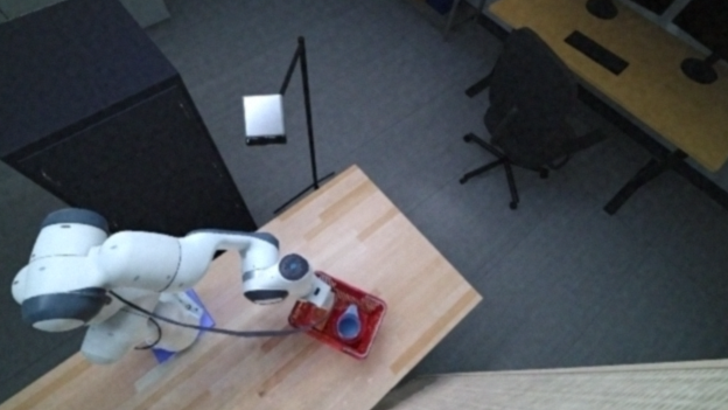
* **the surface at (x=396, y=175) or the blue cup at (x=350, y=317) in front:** The blue cup at (x=350, y=317)
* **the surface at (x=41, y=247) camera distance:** 61 centimeters
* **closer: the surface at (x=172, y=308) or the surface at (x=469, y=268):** The surface at (x=172, y=308)
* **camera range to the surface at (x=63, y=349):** 188 centimeters
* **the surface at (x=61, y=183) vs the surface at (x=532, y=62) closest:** The surface at (x=61, y=183)
